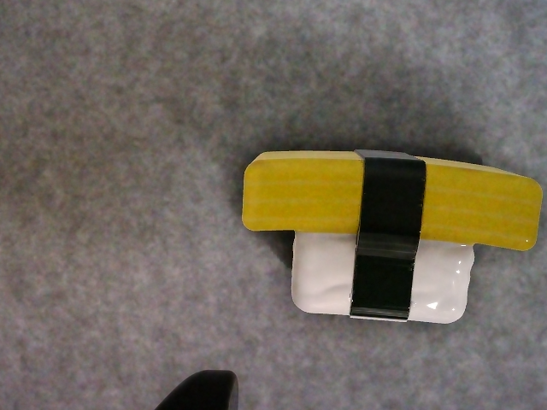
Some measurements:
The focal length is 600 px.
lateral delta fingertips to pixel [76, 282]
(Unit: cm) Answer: The left-right offset of pixel [76, 282] with respect to the end effector is 5.0 cm left.
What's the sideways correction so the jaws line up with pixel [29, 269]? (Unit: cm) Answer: Taken left-right from the claw, pixel [29, 269] is located 6.0 cm left.
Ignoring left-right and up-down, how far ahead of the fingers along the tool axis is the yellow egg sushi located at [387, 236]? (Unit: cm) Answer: To be level with the yellow egg sushi located at [387, 236], the gripper must still advance 2.3 cm.
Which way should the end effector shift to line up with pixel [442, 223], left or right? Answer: Compared with the jaws, pixel [442, 223] is off to the right.
